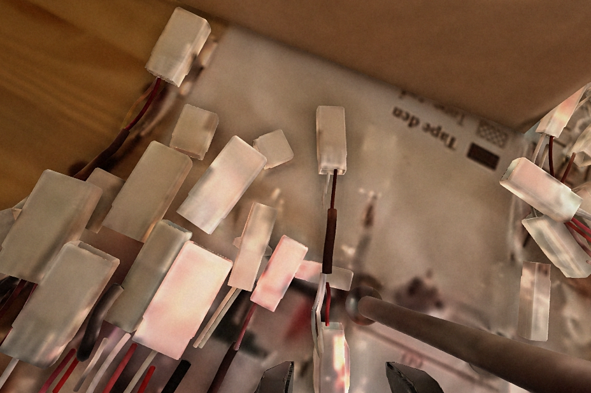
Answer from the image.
Exercise: find the lateral displacement from the fingertips to the surface at column 585, row 232. Tell me briefly. Just about 0.109m to the right.
Exercise: find the lateral displacement from the fingertips to the surface at column 180, row 30. Tell me briefly. Just about 0.065m to the left.
Exercise: find the lateral displacement from the fingertips to the surface at column 553, row 66. Tell me briefly. Just about 0.083m to the right.
Along the approach direction, how far is the surface at column 180, row 30 past the fingertips? Tell me briefly. 0.026m along the approach axis.
Teleop check — nudging the hand 0.01m forward, would it still be short of the surface at column 585, row 232? Yes or no? Yes.
How far in front of the end effector tip, along its axis, is the surface at column 553, row 66? Tell me briefly. Still 0.016m.
